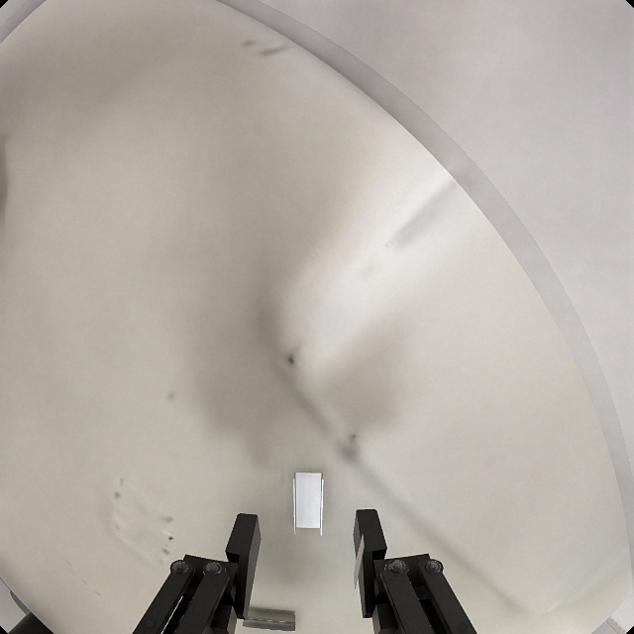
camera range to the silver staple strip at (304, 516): 12.1 centimeters
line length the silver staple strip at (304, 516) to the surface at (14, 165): 29.8 centimeters
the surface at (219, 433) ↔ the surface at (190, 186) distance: 11.2 centimeters
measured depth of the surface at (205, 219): 12.4 centimeters
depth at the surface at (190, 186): 12.4 centimeters
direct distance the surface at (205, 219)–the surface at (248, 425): 9.2 centimeters
